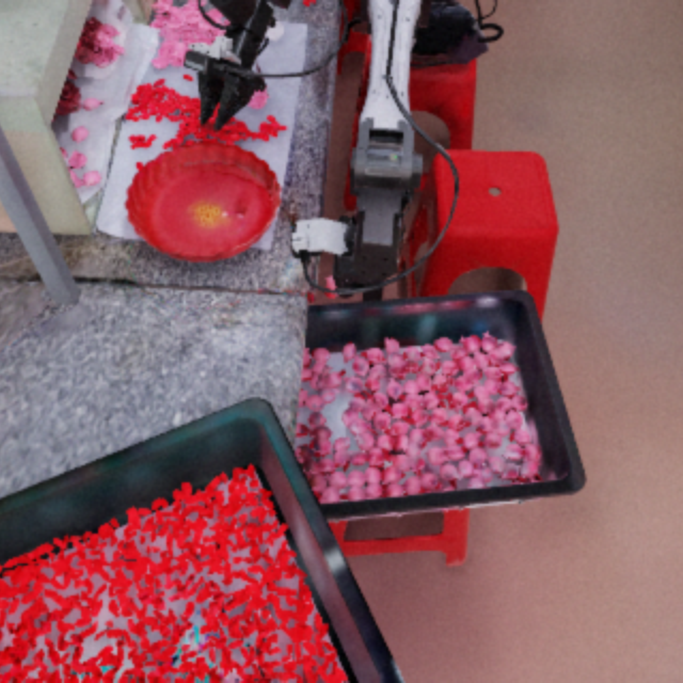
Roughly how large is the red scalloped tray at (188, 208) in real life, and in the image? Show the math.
Physical size ≈ 25.5 cm
Edge pixels: (125, 202), (281, 202)
Size in the image = 281 - 125 = 156 px
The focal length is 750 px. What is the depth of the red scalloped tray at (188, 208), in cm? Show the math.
Depth = focal length · physical size / size in the image = 750 · 25.5 / 156 = 122.6 cm
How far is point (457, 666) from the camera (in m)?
1.582
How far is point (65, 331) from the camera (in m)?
1.145
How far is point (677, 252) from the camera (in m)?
2.219
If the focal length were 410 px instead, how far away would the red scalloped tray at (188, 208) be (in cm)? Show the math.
Depth = focal length · physical size / size in the image = 410 · 25.5 / 156 = 67.0 cm
